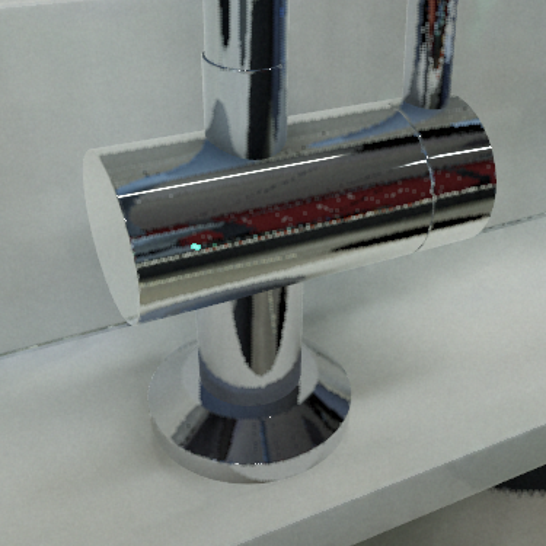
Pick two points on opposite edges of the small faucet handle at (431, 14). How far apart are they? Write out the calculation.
Real size ≈ 1.2 cm
Edge pixels: (406, 13), (457, 16)
Size in the image = √((457 − 406)² + (16 − 13)²) = 51 px
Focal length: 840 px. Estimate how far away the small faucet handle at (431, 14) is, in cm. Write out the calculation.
Distance from the camera = focal length × real size ÷ size in the image = 840 × 1.2 ÷ 51 = 19.8 cm
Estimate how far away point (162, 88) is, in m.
0.225
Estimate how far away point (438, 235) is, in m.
0.208
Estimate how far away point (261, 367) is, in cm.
21.0
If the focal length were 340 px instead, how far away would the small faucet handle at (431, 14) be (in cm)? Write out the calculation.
Distance from the camera = focal length × real size ÷ size in the image = 340 × 1.2 ÷ 51 = 8.0 cm
